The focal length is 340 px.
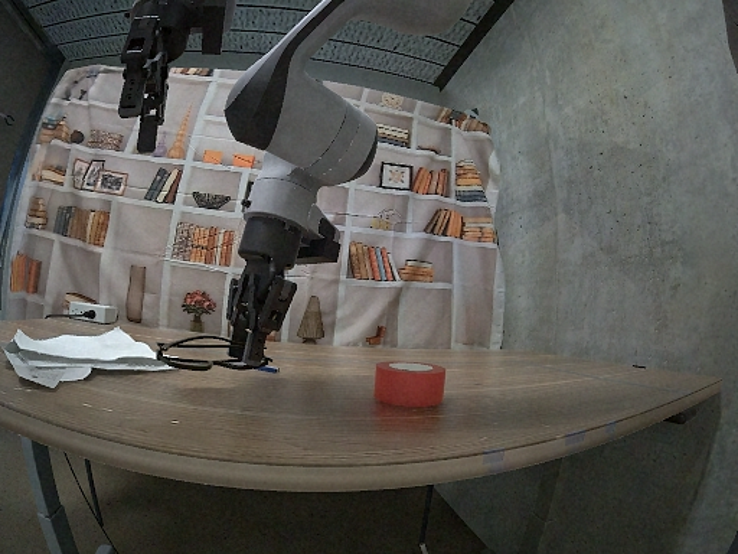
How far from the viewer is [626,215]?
70.2 cm

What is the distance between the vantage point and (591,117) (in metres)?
0.80

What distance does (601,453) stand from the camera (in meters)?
0.67

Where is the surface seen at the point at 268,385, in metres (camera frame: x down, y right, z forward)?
(0.144, -0.132, 0.420)

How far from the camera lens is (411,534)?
115.3 cm

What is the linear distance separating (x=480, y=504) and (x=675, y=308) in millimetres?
1100

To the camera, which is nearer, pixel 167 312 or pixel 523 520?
pixel 167 312

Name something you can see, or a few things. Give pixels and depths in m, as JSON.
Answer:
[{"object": "black glasses", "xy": [165, 346], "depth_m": 0.302}, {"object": "white cloth", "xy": [114, 346], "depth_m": 0.426}, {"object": "white power strip", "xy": [108, 318], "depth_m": 0.743}]

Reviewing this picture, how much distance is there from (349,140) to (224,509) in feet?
5.17

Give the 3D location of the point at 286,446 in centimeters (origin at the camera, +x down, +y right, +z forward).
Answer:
(13.2, -6.4, 23.6)

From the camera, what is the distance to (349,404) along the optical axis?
0.37 metres

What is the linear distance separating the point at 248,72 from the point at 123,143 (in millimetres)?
868

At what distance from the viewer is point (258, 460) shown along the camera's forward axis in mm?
205

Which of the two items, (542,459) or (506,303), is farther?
(506,303)

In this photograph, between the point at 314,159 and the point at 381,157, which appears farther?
the point at 381,157

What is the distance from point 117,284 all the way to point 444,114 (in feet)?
4.10

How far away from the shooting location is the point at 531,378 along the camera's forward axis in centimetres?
56.0

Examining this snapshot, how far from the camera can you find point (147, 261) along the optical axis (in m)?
0.82
